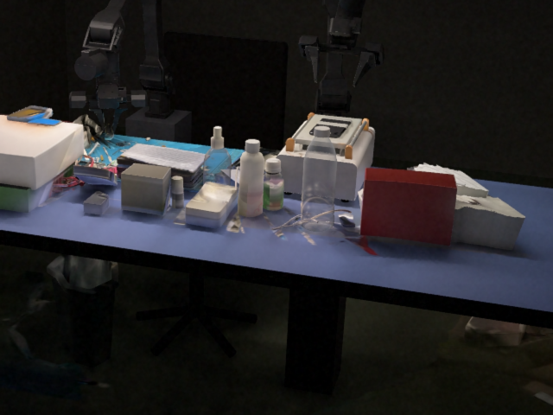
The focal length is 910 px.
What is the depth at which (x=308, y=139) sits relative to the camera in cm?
194.7

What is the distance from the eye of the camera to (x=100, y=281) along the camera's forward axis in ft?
9.31

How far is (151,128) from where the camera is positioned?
2.46 meters

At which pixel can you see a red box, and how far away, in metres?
[394,209], 1.729 metres

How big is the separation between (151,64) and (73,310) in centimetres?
75.2

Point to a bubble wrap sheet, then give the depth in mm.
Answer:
(182, 158), 1966 mm

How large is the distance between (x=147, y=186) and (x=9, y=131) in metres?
0.35

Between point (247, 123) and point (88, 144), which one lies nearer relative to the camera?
point (88, 144)

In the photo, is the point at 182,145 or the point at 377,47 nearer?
the point at 377,47

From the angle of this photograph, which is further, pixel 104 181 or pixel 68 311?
pixel 68 311

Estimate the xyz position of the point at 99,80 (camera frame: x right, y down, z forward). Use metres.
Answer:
(-0.422, -0.302, 2.182)

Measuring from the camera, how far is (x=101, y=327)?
2663mm

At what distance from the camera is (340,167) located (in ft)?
6.27

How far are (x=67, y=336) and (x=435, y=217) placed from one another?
1436 mm

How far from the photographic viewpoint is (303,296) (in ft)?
8.30

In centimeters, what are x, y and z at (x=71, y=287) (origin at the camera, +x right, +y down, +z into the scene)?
(-58.2, 22.7, 259.2)

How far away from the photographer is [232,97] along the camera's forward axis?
285.8cm

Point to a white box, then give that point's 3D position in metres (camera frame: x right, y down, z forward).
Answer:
(33, 160), at (-0.478, -0.092, 1.793)

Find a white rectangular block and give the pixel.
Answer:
(210, 211)

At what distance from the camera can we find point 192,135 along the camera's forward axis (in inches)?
115.63

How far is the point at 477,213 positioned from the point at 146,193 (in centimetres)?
65.0

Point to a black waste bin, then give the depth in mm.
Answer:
(92,303), 2594 mm

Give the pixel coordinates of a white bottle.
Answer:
(246,205)
